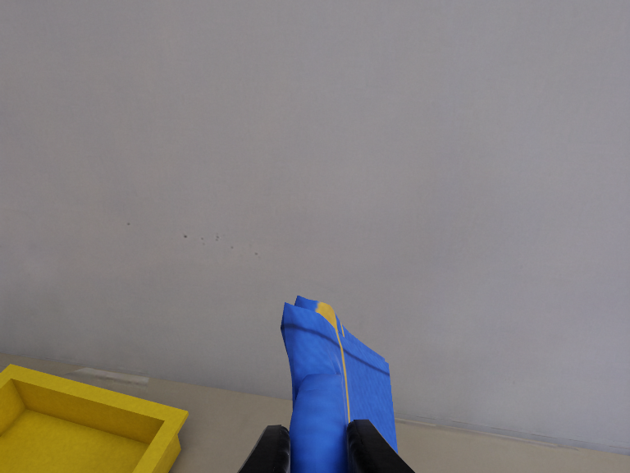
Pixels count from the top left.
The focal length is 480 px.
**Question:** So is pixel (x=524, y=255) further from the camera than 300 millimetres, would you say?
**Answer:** Yes.

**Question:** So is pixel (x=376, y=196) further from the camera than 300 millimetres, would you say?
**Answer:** Yes.

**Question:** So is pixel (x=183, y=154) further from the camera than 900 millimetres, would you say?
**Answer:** No.

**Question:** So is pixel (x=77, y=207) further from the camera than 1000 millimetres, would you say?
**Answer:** No.

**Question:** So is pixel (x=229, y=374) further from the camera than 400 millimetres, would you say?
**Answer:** Yes.

